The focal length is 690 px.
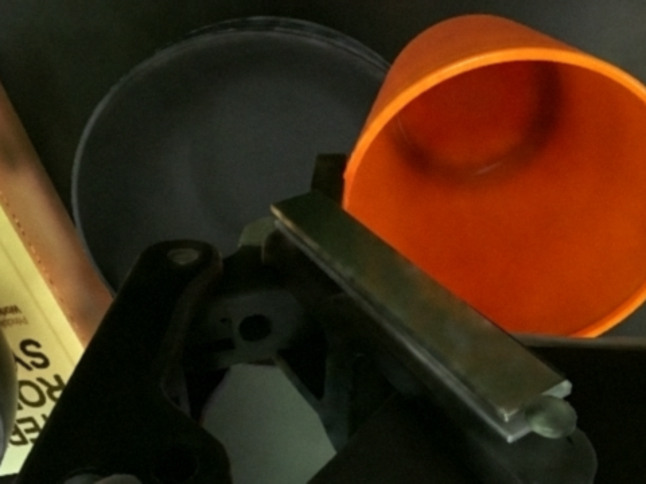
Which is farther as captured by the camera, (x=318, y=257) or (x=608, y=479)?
(x=318, y=257)

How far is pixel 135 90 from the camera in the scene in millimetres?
298

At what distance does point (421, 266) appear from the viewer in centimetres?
19.4

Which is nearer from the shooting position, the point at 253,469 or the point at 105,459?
the point at 105,459

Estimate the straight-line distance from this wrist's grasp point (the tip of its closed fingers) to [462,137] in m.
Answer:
0.06

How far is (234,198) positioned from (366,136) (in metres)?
0.23

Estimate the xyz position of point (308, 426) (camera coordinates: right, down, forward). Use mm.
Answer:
(-10, 126, 473)

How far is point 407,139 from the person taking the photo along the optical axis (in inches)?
9.08

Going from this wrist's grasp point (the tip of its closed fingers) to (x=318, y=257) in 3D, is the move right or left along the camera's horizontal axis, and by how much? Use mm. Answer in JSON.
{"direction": "left", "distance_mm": 44}

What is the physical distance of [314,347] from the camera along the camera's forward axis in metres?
0.12

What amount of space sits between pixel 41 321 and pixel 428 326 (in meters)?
0.35

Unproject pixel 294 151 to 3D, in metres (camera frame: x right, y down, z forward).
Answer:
(-0.014, -0.045, 0.348)

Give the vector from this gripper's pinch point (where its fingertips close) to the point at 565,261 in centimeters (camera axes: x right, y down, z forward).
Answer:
(2.4, 2.0, 1.7)

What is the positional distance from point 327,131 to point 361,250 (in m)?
0.24

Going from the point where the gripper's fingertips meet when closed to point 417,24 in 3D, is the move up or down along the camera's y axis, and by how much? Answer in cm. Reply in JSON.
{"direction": "up", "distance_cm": 9.0}

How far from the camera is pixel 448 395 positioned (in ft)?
0.27

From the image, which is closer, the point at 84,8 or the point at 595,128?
the point at 595,128

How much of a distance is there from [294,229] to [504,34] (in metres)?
0.08

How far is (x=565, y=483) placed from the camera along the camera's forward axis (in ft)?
0.24

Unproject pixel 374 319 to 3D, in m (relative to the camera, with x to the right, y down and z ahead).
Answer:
(0.007, 0.011, 0.095)

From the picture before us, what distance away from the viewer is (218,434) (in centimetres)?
48.2

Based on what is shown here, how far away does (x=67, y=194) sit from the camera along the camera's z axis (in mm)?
393

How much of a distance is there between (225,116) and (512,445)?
0.936 ft

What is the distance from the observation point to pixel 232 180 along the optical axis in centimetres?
35.8

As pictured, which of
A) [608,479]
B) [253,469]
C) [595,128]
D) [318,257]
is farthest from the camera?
[253,469]

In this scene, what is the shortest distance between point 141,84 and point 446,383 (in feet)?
0.81

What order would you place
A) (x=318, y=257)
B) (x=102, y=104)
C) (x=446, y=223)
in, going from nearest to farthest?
(x=318, y=257), (x=446, y=223), (x=102, y=104)
